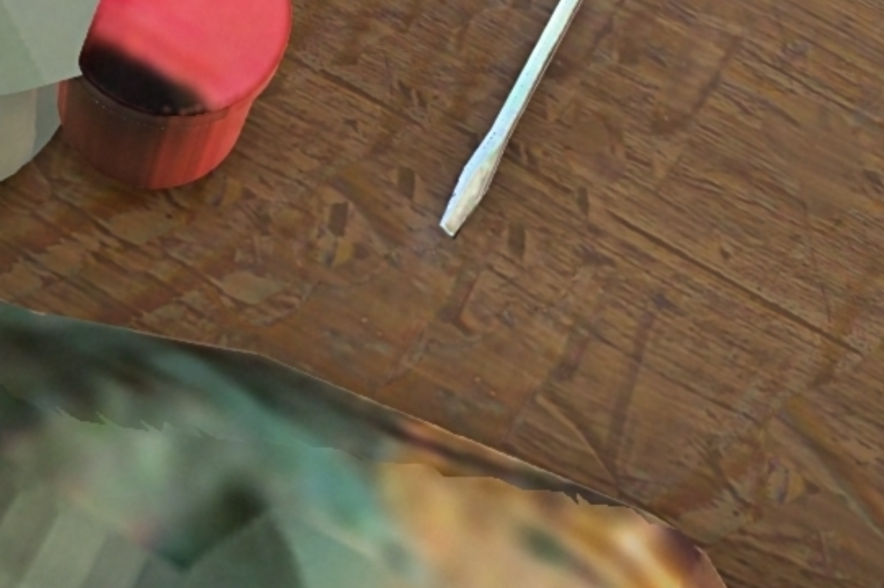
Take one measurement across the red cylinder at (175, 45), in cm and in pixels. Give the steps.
Actual size ≈ 5.3 cm
Endpoints: (90, 26), (275, 69)
Size in the image = √((275 − 90)² + (69 − 26)²) = 190 px
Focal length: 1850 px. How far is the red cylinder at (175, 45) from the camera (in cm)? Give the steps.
Distance from the camera = focal length × actual size ÷ size in the image = 1850 × 5.3 ÷ 190 = 51.6 cm
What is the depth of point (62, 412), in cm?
45.5
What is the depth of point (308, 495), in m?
0.470
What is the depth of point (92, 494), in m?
0.436
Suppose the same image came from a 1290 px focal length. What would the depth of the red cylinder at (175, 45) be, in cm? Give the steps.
Distance from the camera = focal length × actual size ÷ size in the image = 1290 × 5.3 ÷ 190 = 36.0 cm
